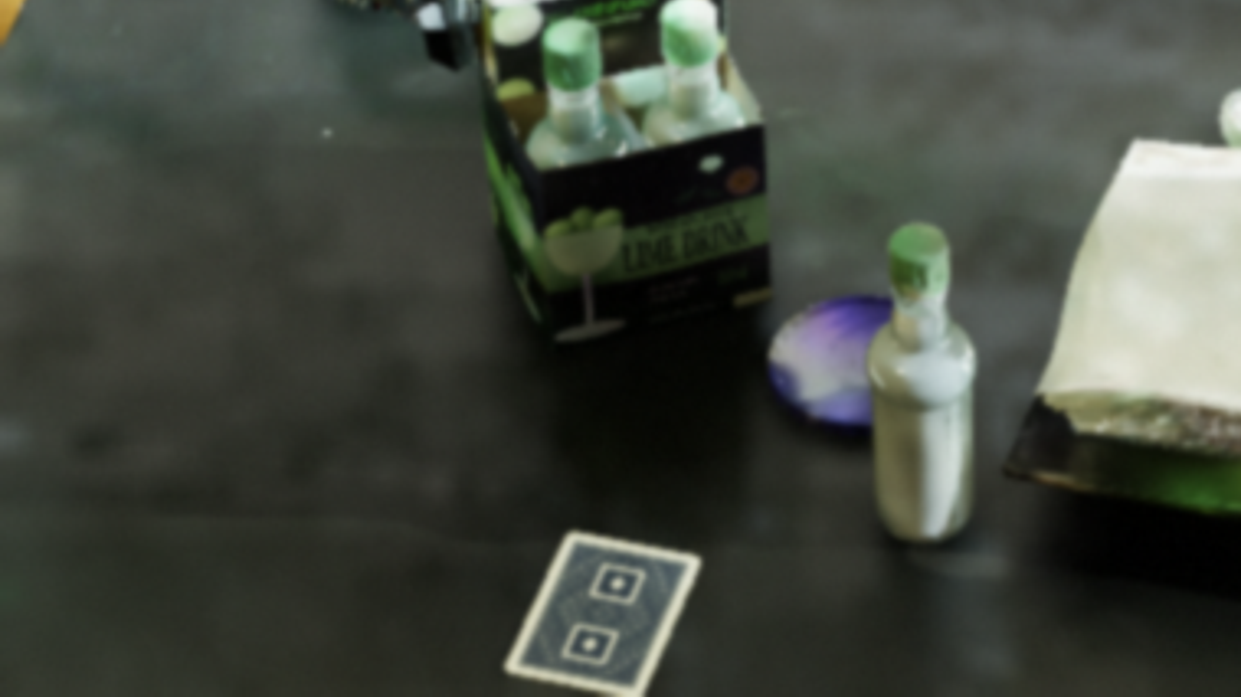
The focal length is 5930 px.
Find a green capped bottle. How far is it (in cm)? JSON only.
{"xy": [918, 472], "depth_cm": 262.0}
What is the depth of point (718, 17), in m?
2.726
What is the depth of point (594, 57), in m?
2.665
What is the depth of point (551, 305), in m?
2.728
